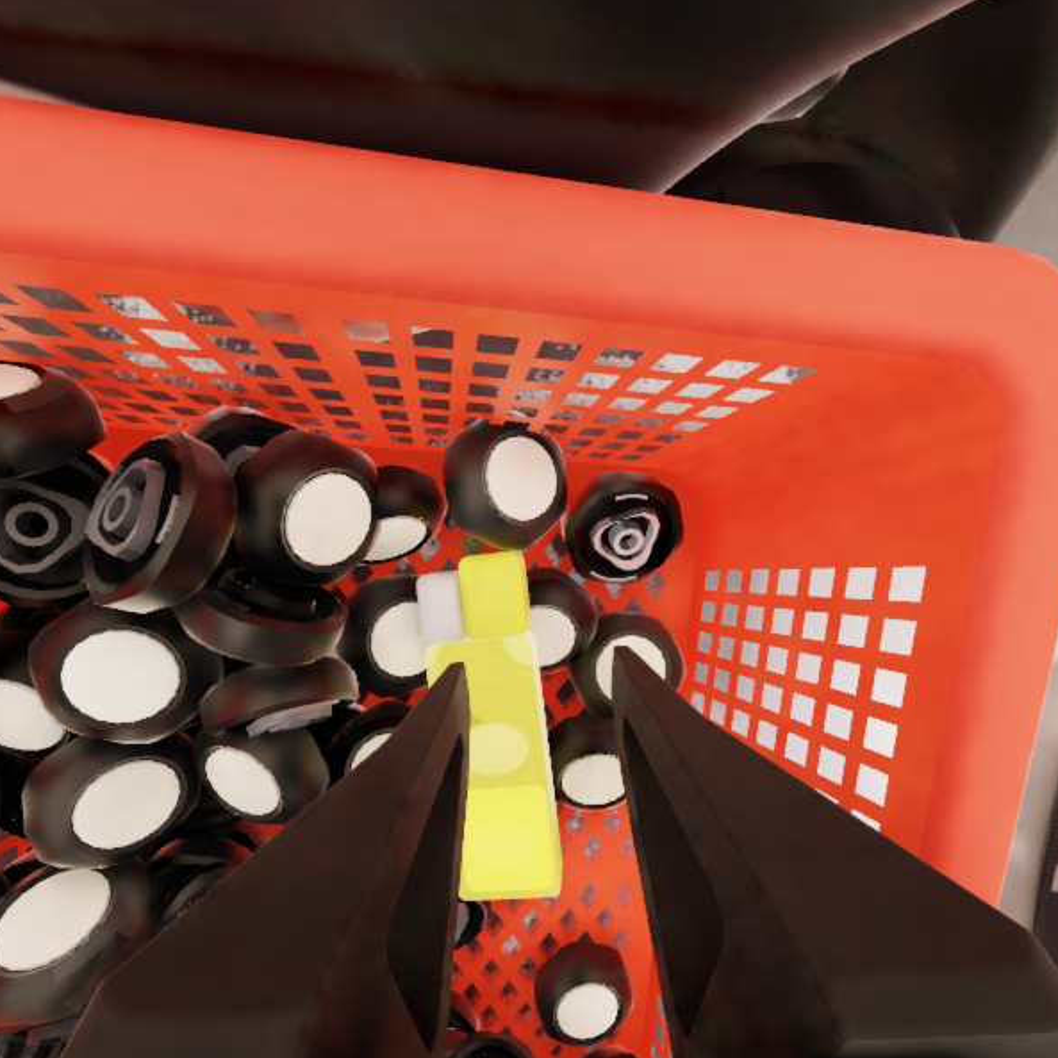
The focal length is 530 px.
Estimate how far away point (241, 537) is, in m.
0.095
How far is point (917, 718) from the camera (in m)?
0.090
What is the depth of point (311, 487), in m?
0.096
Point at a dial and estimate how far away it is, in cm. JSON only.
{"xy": [22, 404], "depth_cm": 7.9}
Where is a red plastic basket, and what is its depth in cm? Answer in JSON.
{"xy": [1007, 430], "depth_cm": 7.7}
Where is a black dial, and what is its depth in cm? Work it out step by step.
Position in the image: (140, 509)
Opposite edges: (126, 610), (194, 439)
Apparent size = √((194 - 126)² + (610 - 439)²) = 184 px
Actual size ≈ 3.0 cm
Depth = focal length × actual size / apparent size = 530 × 3.0 / 184 = 8.6 cm
